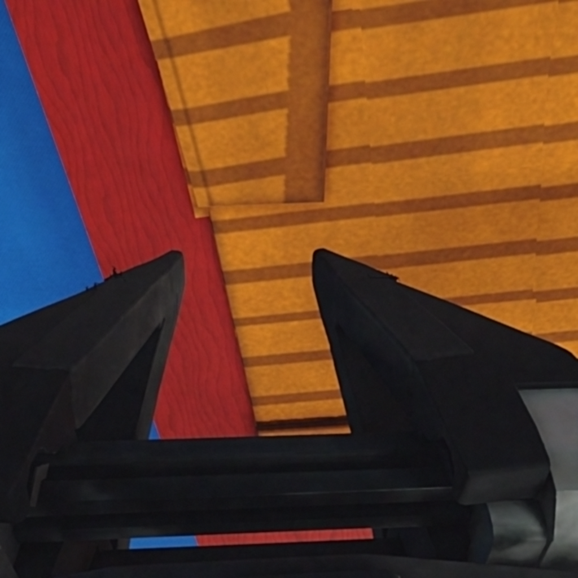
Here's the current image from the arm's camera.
fingertips to the point at 309,424, forward component along the gripper's axis only? Answer in mm.
76 mm.
Determine how far the end effector tips are from the point at 182,322. Answer in mm.
142 mm.
how far in front of the tool tip is the point at 167,88, along the approach
Answer in mm.
100 mm.
Lateral shift needed to align the end effector with the point at 167,88? Answer in mm.
Left 30 mm.
For alignment with the point at 309,424, what lateral step should the arm take? Answer in mm.
Right 26 mm.
